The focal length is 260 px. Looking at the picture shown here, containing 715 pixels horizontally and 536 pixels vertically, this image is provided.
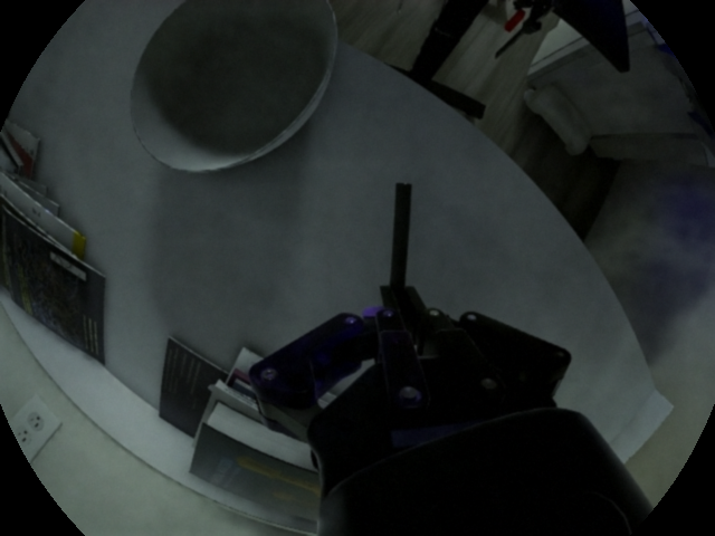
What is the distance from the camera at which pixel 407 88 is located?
189 millimetres

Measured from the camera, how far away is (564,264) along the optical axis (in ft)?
0.79

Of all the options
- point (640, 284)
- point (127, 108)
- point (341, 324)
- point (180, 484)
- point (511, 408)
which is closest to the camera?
point (511, 408)

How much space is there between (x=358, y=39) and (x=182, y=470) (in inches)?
56.49

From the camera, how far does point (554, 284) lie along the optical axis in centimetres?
24.7

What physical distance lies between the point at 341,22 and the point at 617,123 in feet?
4.14

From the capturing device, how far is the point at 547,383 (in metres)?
0.08

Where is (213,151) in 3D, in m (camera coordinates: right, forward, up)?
(-0.124, 0.189, 0.101)

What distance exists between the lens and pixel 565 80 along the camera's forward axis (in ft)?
2.12

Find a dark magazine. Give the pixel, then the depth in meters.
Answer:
[65,298], 0.224 meters

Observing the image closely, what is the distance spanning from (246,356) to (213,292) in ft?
0.25

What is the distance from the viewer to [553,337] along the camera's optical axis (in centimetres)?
27.2

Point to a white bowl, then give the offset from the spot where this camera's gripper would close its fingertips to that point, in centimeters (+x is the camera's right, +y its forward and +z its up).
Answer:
(193, 86), offset (-17.9, 0.4, 19.2)

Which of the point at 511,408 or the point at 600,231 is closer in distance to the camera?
the point at 511,408

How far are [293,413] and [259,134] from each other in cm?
21.0

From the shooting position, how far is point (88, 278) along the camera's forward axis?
229mm

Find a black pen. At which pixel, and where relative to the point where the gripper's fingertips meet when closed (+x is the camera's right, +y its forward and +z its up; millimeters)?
(404, 212), offset (2, -27, 51)

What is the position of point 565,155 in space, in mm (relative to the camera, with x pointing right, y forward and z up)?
(1066, 964, 574)

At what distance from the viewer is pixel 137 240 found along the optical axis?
0.745 ft

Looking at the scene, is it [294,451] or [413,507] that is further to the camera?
[294,451]
